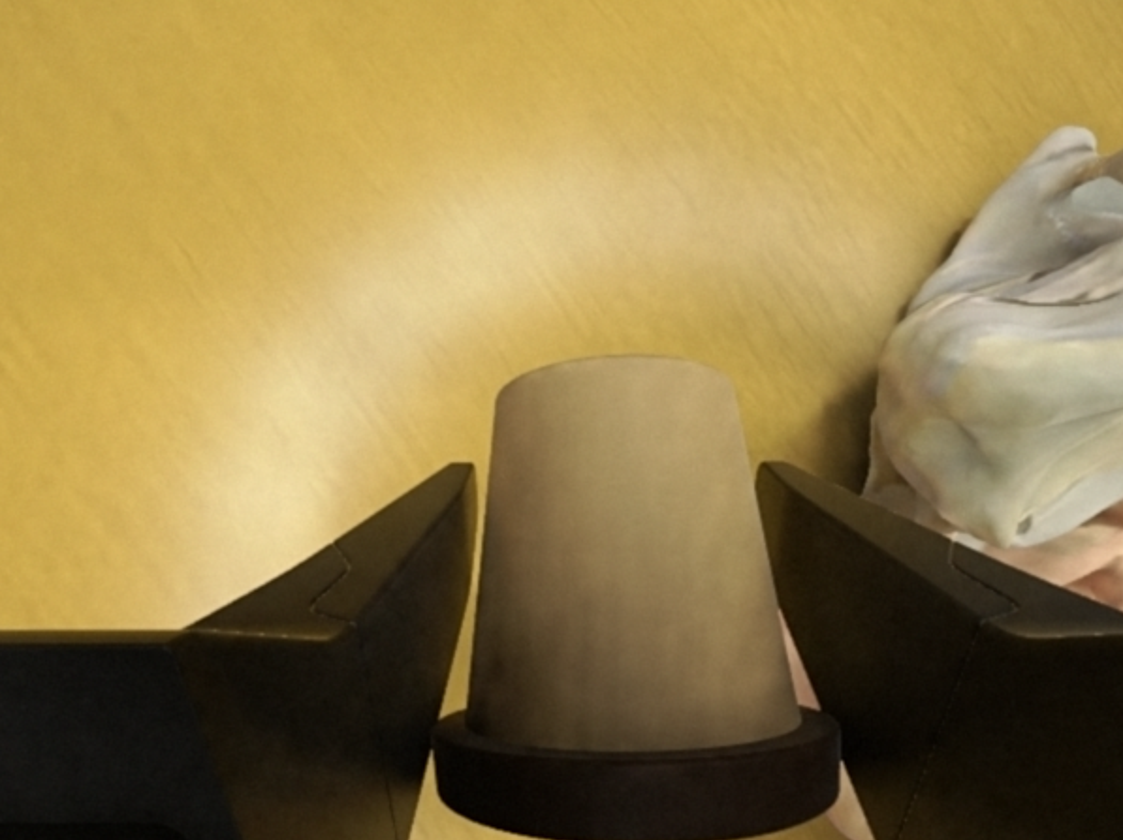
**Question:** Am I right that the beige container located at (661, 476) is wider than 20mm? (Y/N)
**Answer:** Y

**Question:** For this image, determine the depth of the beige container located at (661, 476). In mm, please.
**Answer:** 78mm

